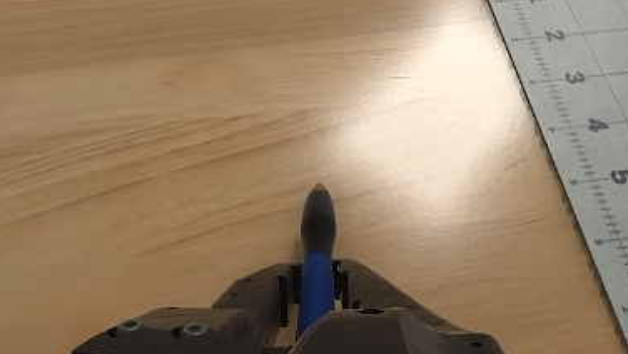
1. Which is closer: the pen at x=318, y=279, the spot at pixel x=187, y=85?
The pen at x=318, y=279.
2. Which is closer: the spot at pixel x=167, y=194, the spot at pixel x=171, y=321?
The spot at pixel x=171, y=321.
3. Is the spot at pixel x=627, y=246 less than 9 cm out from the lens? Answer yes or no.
No.
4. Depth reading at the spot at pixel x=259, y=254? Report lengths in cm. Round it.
21 cm.
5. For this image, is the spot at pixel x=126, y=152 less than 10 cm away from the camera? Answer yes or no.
No.
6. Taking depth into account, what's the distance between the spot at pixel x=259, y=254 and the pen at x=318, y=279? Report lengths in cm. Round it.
6 cm.
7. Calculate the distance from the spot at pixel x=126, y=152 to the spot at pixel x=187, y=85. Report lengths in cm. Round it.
4 cm.
